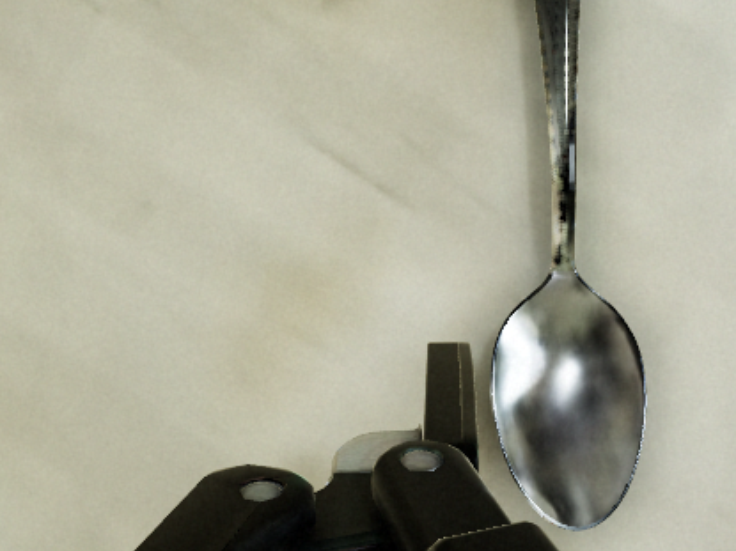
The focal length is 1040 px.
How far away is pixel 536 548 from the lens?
97 mm

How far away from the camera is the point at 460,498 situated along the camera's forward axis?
0.11 meters

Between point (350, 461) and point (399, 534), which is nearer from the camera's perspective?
point (399, 534)

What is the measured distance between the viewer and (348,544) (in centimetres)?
11.7

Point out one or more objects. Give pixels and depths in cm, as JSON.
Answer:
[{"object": "silver spoon", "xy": [575, 388], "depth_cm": 23.3}]

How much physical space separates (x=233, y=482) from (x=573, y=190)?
12.8 centimetres

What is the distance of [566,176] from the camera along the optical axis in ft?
0.73

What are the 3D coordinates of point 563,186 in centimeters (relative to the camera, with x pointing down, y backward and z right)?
(-1.9, -22.3, 4.3)

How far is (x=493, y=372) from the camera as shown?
0.23 metres

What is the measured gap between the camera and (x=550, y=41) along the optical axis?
0.23 m

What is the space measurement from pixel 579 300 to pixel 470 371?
0.283 ft

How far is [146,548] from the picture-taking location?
0.11 metres

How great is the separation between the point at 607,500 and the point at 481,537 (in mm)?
131

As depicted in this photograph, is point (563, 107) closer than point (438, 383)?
No

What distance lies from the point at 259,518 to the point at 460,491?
22mm

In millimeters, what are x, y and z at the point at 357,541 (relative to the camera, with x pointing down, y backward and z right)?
(30, -117, -1)

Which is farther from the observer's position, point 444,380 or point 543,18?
point 543,18

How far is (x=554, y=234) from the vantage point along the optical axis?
0.744 ft
